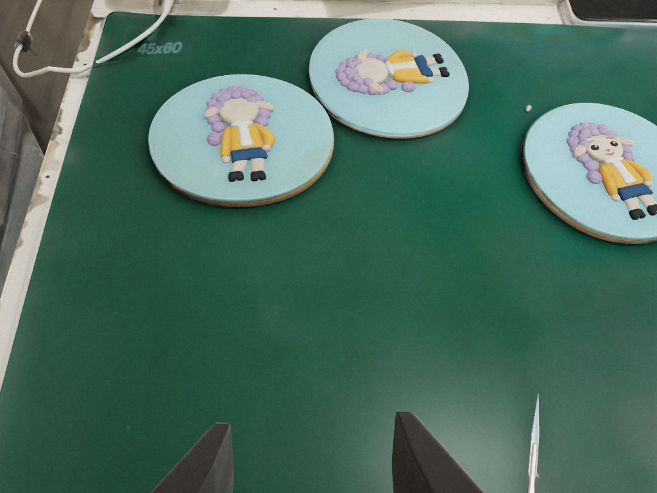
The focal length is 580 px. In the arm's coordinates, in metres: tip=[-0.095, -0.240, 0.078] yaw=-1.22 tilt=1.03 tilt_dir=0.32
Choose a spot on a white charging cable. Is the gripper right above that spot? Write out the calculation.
White charging cable: at (24, 43)
Where the gripper would land: below the picture
Error right in the picture: about -0.200 m
Error up in the picture: about 0.316 m
Picture right, in the arm's axes = (cos(yaw), sin(yaw)) = (cos(-1.22), sin(-1.22)) = (0.344, -0.939)
Picture up, in the arm's axes = (-sin(yaw), cos(yaw)) = (0.939, 0.344)
Move = error right * picture right + error up * picture up = -0.200 * (0.344, -0.939) + 0.316 * (0.939, 0.344) = (0.228, 0.297) m
Target = tip + move = (-0.095, -0.240) + (0.228, 0.297) = (0.133, 0.057) m
Distance to move = sqrt(0.228^2 + 0.297^2) = 0.374 m
Lined up (within 0.02 m)? 0.374 >= 0.02, so no
